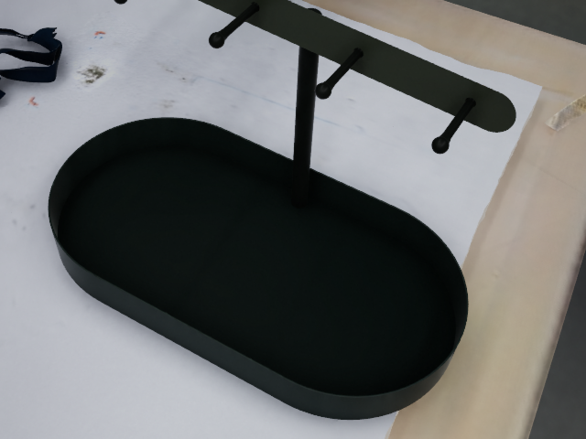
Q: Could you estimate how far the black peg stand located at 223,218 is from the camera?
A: 59.5 cm.
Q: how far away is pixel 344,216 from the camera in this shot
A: 60.3 cm.
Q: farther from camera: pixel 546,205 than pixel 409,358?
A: Yes.
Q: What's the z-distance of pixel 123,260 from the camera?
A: 56.6 cm.
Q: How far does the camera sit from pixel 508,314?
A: 58.9 cm.
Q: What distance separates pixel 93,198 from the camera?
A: 59.9 cm.
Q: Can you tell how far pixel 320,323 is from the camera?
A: 54.5 cm.
